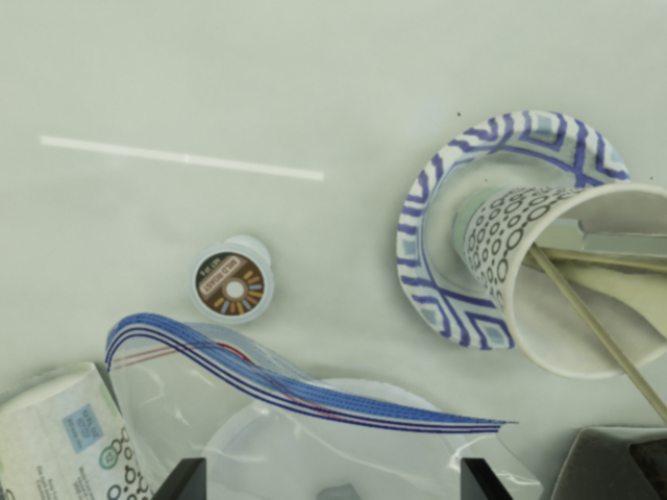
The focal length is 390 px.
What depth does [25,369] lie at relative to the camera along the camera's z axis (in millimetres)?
291

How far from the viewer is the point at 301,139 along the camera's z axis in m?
0.253

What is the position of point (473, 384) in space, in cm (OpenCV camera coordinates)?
(11.2, 10.8, 31.1)

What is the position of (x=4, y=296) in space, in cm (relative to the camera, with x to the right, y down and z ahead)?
(-22.8, 3.2, 27.4)

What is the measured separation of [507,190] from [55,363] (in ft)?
1.090

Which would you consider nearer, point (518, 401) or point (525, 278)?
point (525, 278)

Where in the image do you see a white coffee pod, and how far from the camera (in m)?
(216, 272), 0.227 m

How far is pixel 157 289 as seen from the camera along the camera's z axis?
277 mm

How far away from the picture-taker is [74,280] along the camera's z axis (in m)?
0.273

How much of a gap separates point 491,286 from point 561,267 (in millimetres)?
58

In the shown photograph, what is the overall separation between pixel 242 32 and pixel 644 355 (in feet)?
0.884

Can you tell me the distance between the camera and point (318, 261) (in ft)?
0.908

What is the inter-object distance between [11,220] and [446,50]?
0.986 ft

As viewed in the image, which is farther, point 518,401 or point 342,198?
point 518,401

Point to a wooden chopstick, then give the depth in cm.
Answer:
(607, 340), 17.8 cm

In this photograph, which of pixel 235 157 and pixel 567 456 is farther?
pixel 567 456

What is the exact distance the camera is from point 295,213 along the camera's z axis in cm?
26.6

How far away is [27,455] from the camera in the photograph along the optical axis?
9.15 inches

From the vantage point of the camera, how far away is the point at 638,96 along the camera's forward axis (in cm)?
25.4
